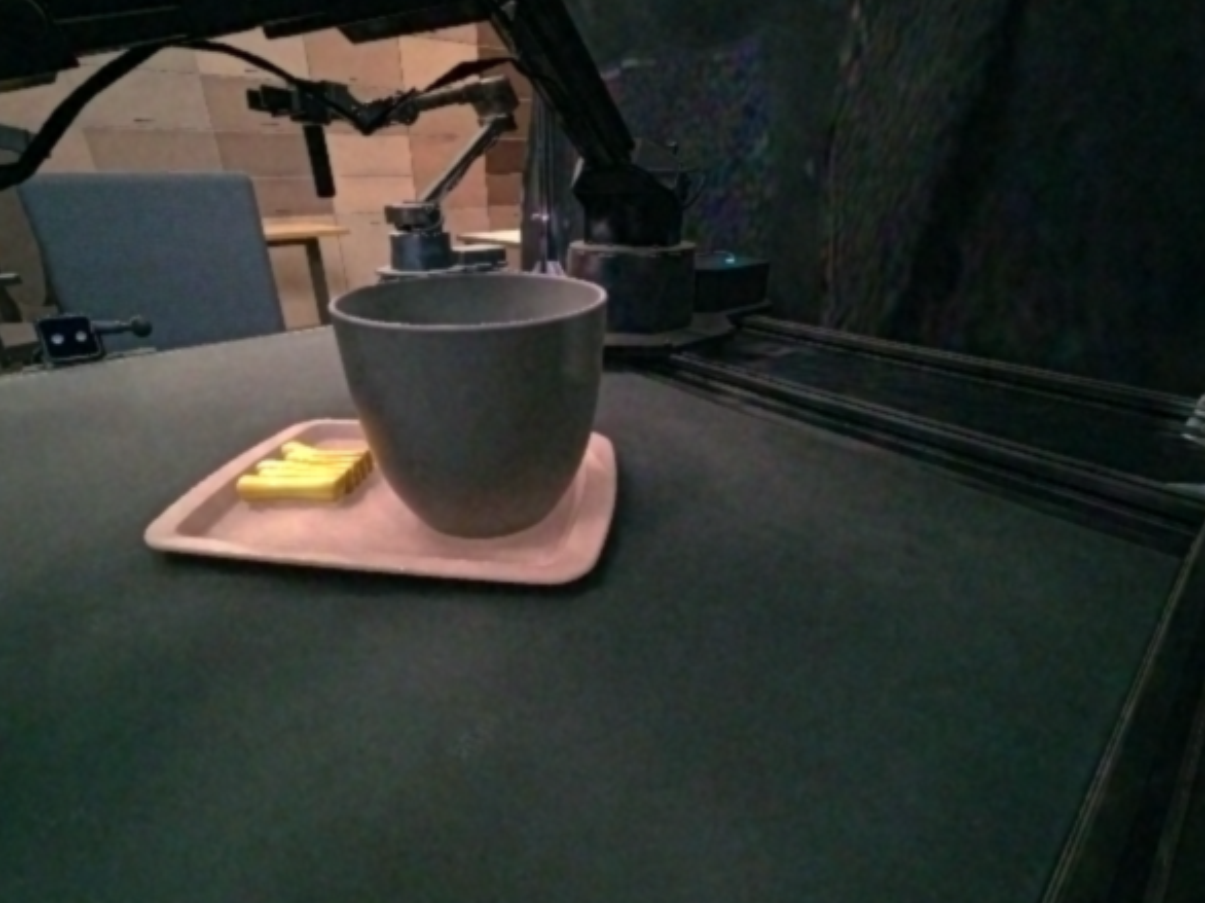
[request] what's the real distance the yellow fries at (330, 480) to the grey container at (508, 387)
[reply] 13.6 cm
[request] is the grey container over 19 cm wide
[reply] no
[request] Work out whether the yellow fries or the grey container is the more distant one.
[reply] the yellow fries
